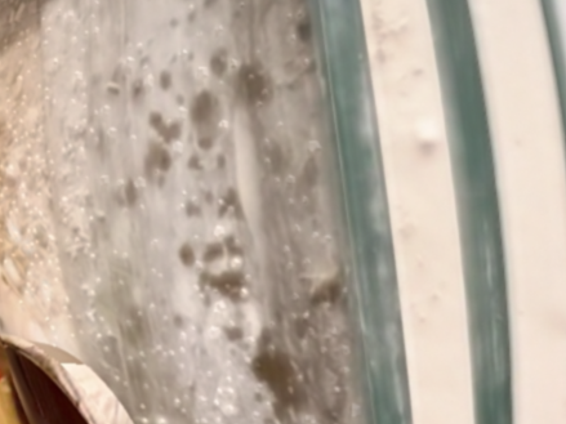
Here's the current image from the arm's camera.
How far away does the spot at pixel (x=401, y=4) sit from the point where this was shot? 20.8 centimetres.
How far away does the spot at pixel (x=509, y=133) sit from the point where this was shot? 19.3 centimetres.
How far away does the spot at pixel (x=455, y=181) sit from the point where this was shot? 20.6 centimetres.
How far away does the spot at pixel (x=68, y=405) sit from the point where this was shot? 29.5 centimetres.
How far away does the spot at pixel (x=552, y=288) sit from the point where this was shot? 18.8 centimetres.
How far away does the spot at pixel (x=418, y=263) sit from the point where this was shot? 21.1 centimetres.
